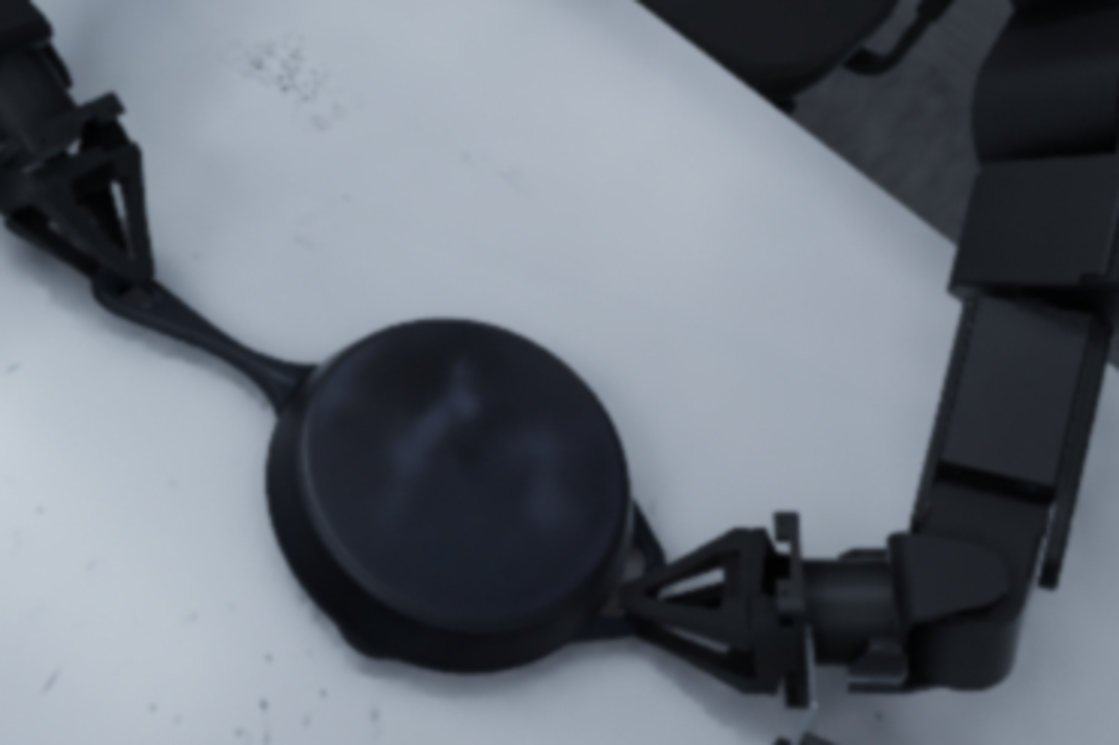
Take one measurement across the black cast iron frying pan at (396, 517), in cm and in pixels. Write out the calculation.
Actual size ≈ 19.0 cm
Edge pixels: (271, 520), (526, 337)
Size in the image = √((526 − 271)² + (520 − 337)²) = 314 px
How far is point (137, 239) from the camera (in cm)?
64.2
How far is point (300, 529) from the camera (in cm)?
58.0
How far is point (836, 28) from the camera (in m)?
1.572
